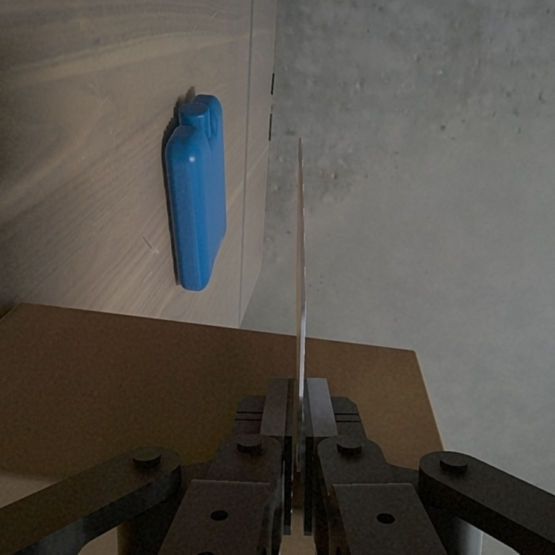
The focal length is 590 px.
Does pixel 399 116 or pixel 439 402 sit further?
pixel 439 402

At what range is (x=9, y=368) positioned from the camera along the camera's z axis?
18.3cm

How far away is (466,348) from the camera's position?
1.07m

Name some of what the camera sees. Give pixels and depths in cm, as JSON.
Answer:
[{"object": "white card", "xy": [300, 380], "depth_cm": 12.7}]

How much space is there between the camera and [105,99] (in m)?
0.29

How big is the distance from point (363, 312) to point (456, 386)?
23.3cm

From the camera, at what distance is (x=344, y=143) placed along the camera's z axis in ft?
3.10

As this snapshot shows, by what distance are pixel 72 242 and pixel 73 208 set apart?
0.01 metres

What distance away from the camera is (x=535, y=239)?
0.97 meters

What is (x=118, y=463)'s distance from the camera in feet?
0.34

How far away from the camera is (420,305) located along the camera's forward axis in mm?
1044

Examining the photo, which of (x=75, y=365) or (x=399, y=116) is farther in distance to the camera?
(x=399, y=116)

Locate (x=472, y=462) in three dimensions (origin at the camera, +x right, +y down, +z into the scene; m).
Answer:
(0.035, 0.033, 0.106)

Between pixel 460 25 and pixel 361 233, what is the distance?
35.2 centimetres

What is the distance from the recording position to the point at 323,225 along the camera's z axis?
1.00 meters

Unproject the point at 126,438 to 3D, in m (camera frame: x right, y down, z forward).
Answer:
(-0.041, 0.043, 0.159)

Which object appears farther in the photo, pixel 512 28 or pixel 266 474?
pixel 512 28

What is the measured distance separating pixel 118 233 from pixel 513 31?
0.76 meters
